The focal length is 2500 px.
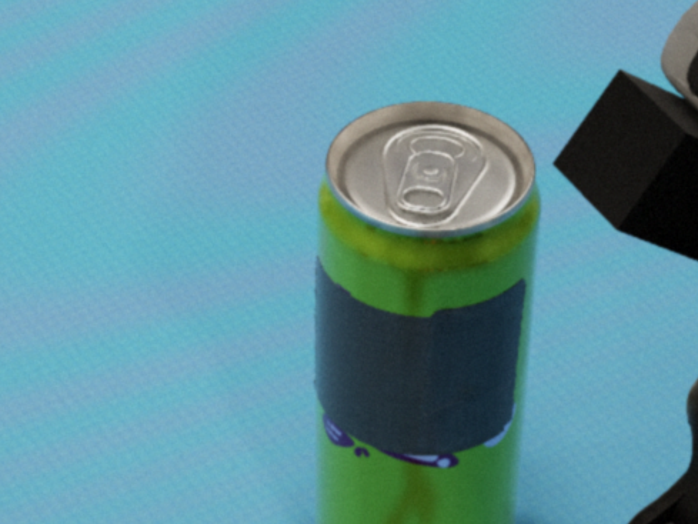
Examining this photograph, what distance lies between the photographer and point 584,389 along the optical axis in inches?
30.97

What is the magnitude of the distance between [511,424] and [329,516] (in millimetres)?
61

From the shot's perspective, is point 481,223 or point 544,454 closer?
point 481,223

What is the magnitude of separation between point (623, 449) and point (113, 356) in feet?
0.54

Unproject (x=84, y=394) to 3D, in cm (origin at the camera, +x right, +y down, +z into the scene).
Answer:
(-8.2, 4.1, 78.2)

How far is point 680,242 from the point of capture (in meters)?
0.53

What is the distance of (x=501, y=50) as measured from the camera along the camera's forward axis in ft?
3.04

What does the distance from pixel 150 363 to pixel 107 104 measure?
0.450 feet

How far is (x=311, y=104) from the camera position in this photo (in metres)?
0.90

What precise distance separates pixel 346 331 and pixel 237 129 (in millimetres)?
250

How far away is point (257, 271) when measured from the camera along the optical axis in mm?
828

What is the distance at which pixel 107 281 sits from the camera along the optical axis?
823 mm

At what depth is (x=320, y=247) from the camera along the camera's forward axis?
646 millimetres

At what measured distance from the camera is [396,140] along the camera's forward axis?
2.136 feet

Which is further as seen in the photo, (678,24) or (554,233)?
(554,233)

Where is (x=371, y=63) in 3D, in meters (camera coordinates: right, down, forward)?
(0.008, -0.073, 0.918)

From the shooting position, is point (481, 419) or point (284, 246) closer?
point (481, 419)
